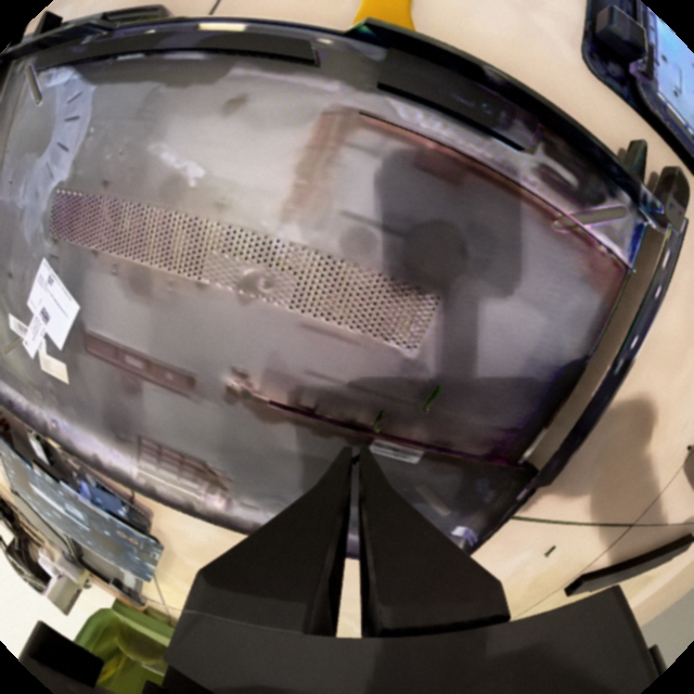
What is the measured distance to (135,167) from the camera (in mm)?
79

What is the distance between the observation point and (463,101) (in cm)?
6.7

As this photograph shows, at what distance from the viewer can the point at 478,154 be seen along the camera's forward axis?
7.9cm

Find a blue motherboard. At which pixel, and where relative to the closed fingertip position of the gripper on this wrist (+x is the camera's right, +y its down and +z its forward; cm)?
(38, 480), offset (-26.7, 7.4, 4.7)

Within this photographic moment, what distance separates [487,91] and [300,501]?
4.85 inches

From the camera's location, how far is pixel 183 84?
68 mm

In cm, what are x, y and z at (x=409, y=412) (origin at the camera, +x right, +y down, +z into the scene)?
(2.4, 2.5, 11.6)

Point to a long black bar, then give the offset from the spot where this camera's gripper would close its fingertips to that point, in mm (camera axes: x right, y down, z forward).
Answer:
(591, 583), offset (246, 200, 73)

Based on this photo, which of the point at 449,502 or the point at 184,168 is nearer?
the point at 184,168

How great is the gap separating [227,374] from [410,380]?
0.221 ft

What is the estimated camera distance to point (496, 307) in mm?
99

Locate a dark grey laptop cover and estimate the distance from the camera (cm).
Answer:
[164,126], 7.4 cm

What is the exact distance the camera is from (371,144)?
0.079 metres

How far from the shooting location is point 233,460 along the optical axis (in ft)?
0.421

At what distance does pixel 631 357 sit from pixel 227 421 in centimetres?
17.0

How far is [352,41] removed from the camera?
0.210 ft

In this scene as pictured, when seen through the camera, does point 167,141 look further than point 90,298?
No

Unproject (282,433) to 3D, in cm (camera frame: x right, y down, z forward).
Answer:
(-2.6, 3.5, 12.1)

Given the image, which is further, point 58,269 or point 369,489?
point 58,269

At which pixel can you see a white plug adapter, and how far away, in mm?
(76, 574), 232 mm

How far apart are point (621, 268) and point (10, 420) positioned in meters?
0.426
